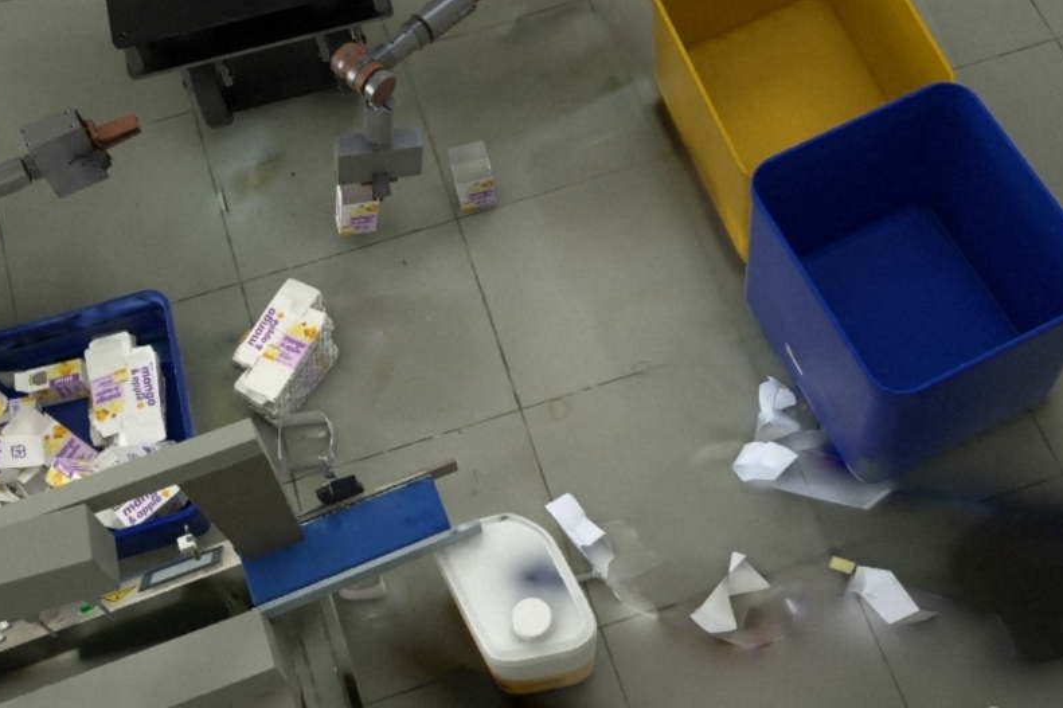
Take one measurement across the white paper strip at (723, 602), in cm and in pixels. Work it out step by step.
Real size ≈ 12.4 cm
Edge pixels: (702, 628), (752, 567)
Size in the image = √((752 − 702)² + (628 − 567)²) = 79 px
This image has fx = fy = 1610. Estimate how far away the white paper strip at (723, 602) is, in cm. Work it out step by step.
Distance = focal length × real size ÷ size in the image = 1610 × 12.4 ÷ 79 = 252.7 cm
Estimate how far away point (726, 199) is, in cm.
279.0
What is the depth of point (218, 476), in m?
2.051
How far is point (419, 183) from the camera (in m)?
2.971
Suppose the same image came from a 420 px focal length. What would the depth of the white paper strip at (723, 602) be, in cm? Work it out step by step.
Distance = focal length × real size ÷ size in the image = 420 × 12.4 ÷ 79 = 65.9 cm
